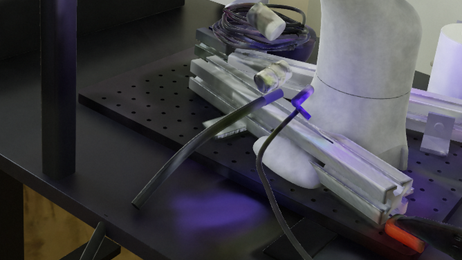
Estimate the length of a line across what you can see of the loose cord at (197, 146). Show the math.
Real size ≈ 17.3 cm
Edges: (131, 203), (256, 98)
Size in pixels = √((256 − 131)² + (203 − 98)²) = 163 px
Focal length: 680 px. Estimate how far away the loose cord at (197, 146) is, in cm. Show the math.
Distance = focal length × real size / size in pixels = 680 × 17.3 / 163 = 72.2 cm
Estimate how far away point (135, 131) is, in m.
0.800
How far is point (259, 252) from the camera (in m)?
0.624
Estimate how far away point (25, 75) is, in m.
0.907
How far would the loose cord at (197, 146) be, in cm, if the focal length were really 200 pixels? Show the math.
Distance = focal length × real size / size in pixels = 200 × 17.3 / 163 = 21.2 cm
